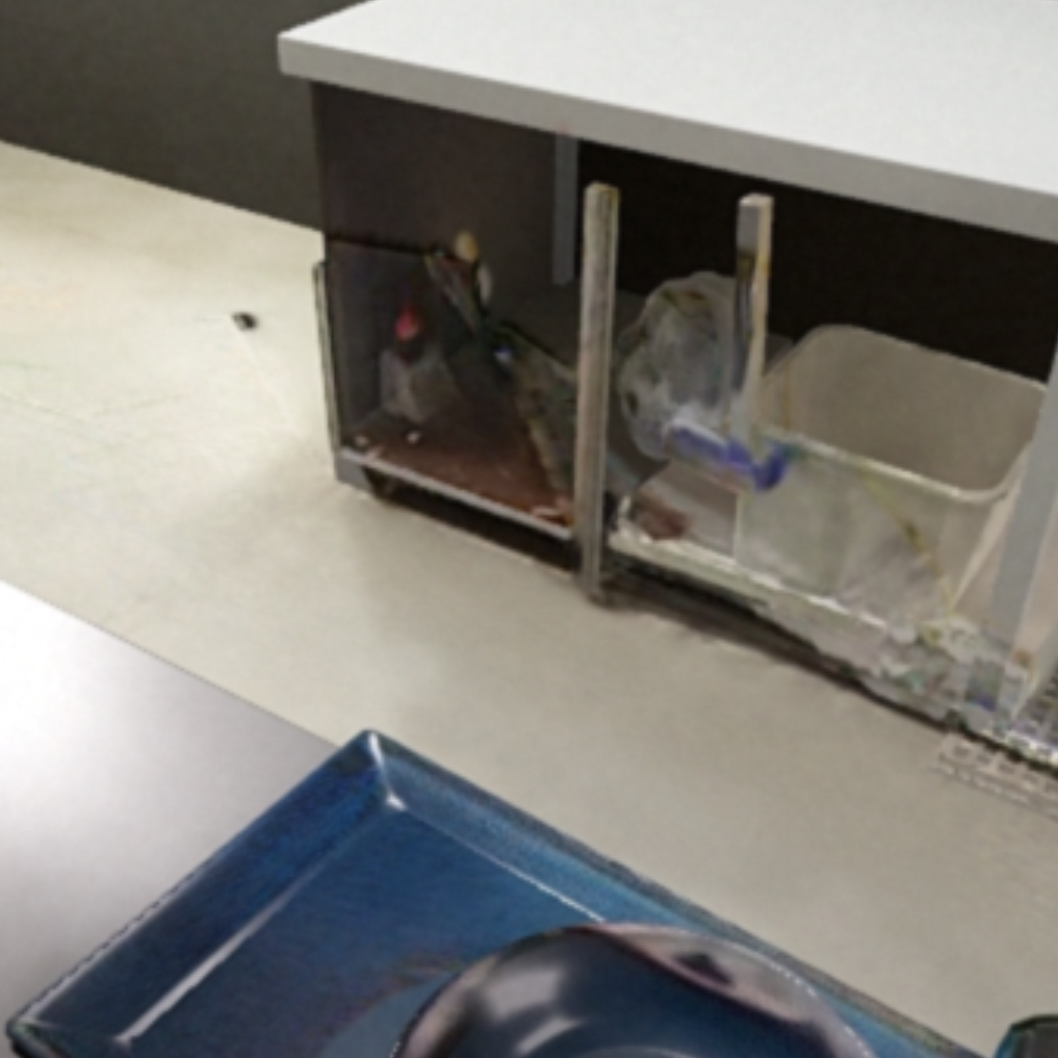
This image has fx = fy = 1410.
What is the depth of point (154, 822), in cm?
61.5
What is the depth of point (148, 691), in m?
0.683
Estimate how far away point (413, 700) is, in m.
1.716
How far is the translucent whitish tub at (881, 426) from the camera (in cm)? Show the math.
Physical span ~ 33.8 cm
Edge pixels: (840, 602), (917, 346)
Apparent span = sqrt((917 - 840)**2 + (602 - 346)**2) = 267 px
Distance = focal length * physical span / apparent span = 1410 * 33.8 / 267 = 178.5 cm
